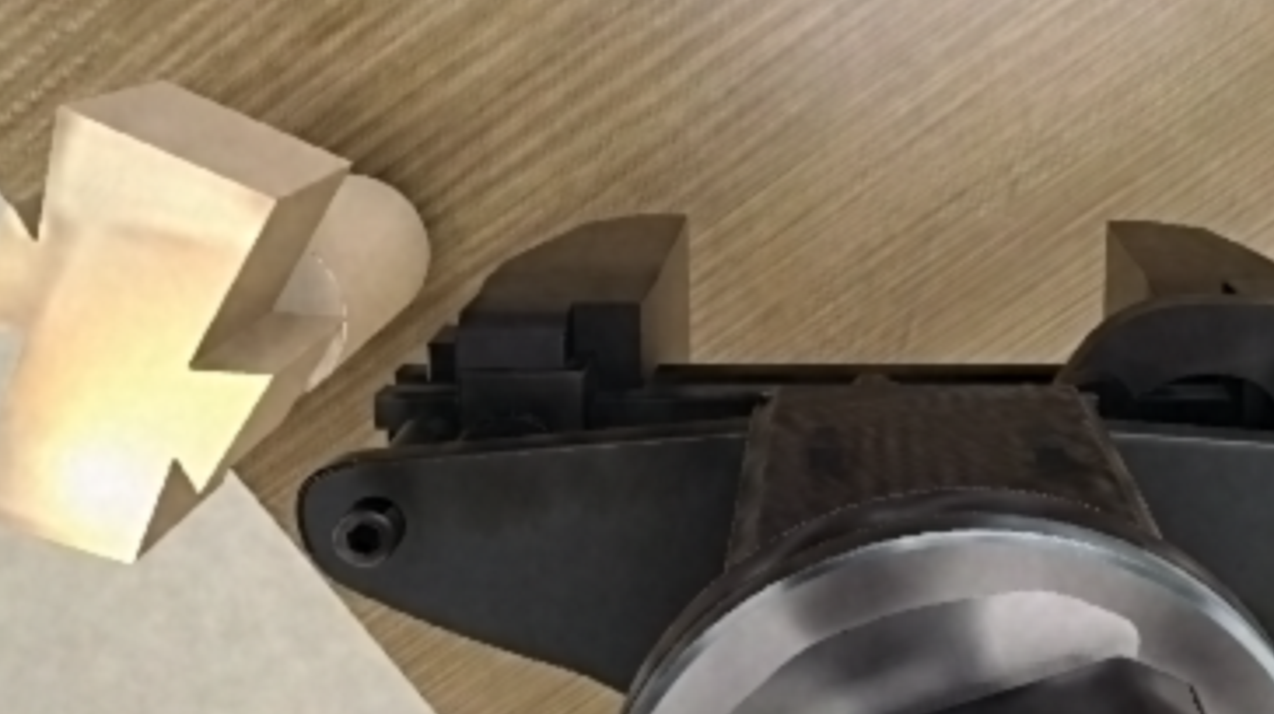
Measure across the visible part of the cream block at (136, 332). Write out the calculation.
True size: about 6.6 cm
Edges: (29, 531), (253, 119)
Size in the image = sqrt((253 - 29)^2 + (531 - 119)^2) = 469 px
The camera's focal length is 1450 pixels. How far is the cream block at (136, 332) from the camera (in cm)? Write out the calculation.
Depth = focal length * true size / size in the image = 1450 * 6.6 / 469 = 20.4 cm
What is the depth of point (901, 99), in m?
0.27
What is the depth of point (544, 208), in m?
0.28
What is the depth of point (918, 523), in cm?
7.3
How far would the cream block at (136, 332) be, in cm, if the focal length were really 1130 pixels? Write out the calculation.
Depth = focal length * true size / size in the image = 1130 * 6.6 / 469 = 15.9 cm
